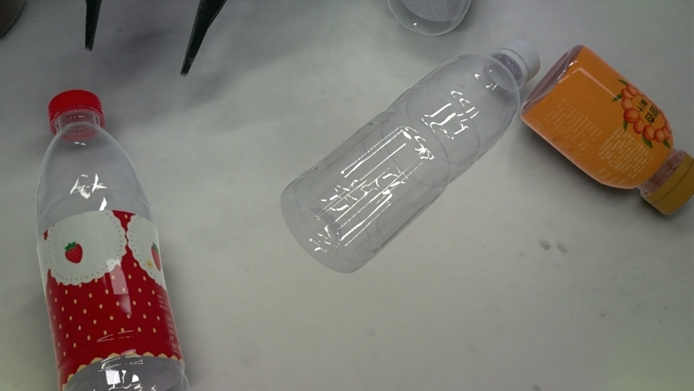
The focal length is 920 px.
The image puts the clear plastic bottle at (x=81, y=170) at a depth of 50.6 centimetres.
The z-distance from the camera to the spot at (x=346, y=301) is 56.0 centimetres.
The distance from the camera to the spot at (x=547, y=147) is 64.6 centimetres.
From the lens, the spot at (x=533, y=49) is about 63.0 centimetres away.
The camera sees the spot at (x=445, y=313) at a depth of 56.6 centimetres.
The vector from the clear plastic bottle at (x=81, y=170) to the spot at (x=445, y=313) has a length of 23.1 centimetres.
